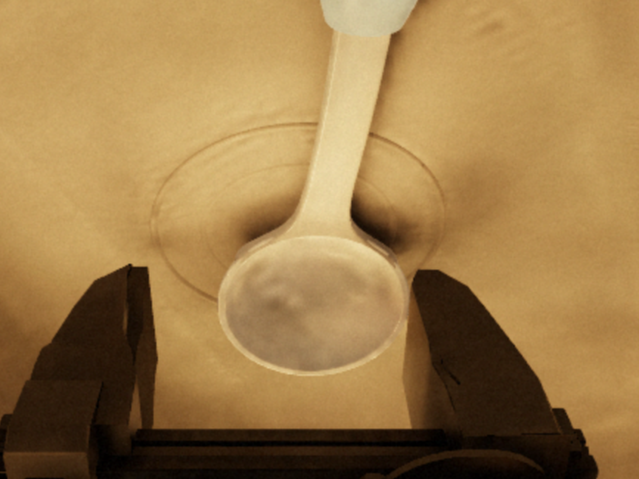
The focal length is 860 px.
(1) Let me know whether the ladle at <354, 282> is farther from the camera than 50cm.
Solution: Nope.
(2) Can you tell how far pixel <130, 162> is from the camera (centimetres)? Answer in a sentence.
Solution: Along the camera's viewing axis, pixel <130, 162> is 16cm out.
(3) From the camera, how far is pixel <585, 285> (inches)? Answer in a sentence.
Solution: In this image, the depth of pixel <585, 285> is roughly 8in.
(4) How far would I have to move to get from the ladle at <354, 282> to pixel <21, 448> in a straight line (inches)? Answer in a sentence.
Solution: Between the ladle at <354, 282> and pixel <21, 448>, the distance is 3in.
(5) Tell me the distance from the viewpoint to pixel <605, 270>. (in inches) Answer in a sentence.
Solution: Looking through the camera, pixel <605, 270> is about 8in away.
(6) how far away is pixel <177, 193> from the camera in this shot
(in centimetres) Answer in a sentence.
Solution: In this image, the depth of pixel <177, 193> is roughly 17cm.
